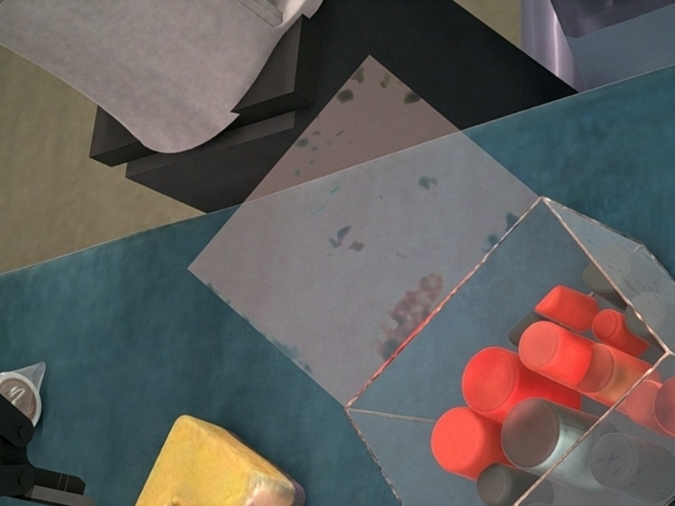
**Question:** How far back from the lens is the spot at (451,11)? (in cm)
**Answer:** The camera is separated from the spot at (451,11) by 80.5 cm.

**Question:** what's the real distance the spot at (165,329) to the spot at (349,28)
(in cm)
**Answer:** The distance of the spot at (165,329) from the spot at (349,28) is about 19.9 cm.

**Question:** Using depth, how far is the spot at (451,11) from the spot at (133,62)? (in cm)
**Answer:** Measured point to point, the spot at (451,11) and the spot at (133,62) are 23.6 cm apart.

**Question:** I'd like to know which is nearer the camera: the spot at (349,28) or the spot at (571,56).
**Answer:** Between the spot at (349,28) and the spot at (571,56), the lens is nearest to the spot at (349,28).

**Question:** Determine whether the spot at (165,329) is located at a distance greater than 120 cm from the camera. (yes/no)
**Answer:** No

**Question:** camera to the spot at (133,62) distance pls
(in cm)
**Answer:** The distance between the lens and the spot at (133,62) is 65.8 cm.

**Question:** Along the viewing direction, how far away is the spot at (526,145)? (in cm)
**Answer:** The distance between the lens and the spot at (526,145) is 56.3 cm.

